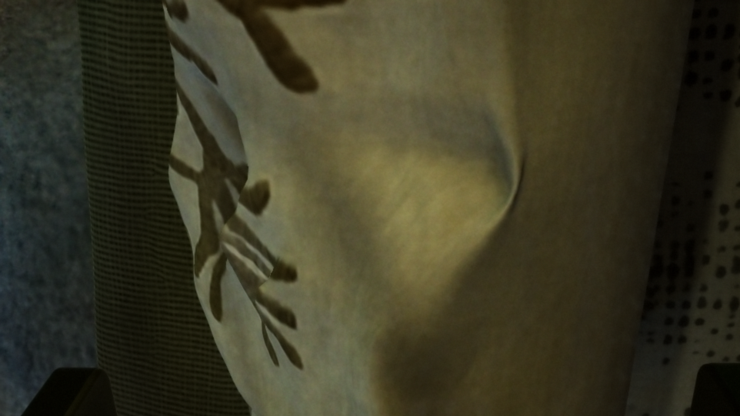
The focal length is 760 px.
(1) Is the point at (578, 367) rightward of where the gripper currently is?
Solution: Yes
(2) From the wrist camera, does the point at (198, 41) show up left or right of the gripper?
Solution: Left
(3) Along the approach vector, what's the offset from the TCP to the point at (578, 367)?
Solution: 0.010 metres
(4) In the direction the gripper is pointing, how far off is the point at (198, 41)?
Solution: 0.008 metres
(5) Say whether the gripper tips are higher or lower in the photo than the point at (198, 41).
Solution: Lower
